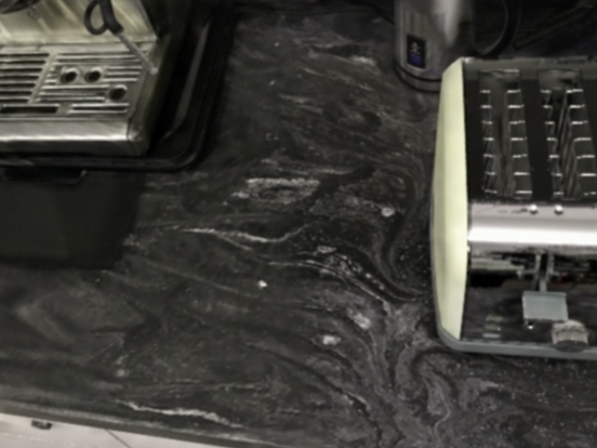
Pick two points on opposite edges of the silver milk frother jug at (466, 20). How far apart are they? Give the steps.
Physical size ≈ 13.9 cm
Endpoints: (395, 22), (520, 20)
Size in the image = √((520 - 395)² + (22 - 20)²) = 125 px
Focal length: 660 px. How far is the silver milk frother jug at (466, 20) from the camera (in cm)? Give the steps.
Depth = focal length · physical size / size in the image = 660 · 13.9 / 125 = 73.4 cm
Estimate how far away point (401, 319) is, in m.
0.660
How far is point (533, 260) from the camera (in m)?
0.510
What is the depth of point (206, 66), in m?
0.881
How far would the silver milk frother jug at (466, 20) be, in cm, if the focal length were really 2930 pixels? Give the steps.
Depth = focal length · physical size / size in the image = 2930 · 13.9 / 125 = 325.8 cm
